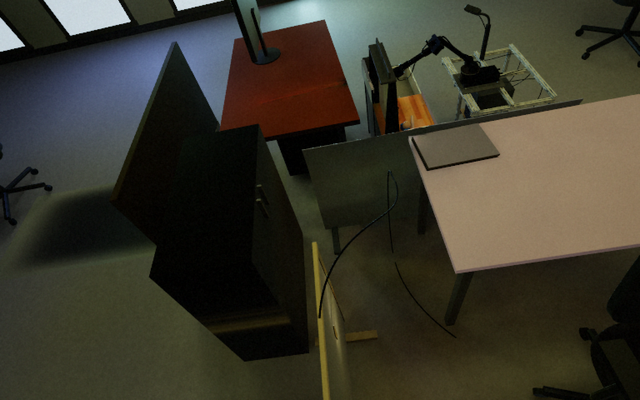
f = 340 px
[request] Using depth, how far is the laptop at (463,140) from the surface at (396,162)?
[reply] Around 0.39 m, point to point.
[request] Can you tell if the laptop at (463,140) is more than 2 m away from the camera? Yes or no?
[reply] No.
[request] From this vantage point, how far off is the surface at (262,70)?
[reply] 2.20 m or so.
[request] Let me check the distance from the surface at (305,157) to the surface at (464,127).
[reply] Approximately 0.76 m.
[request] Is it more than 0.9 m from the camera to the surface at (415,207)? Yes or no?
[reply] Yes.
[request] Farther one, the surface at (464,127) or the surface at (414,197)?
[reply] It's the surface at (414,197).
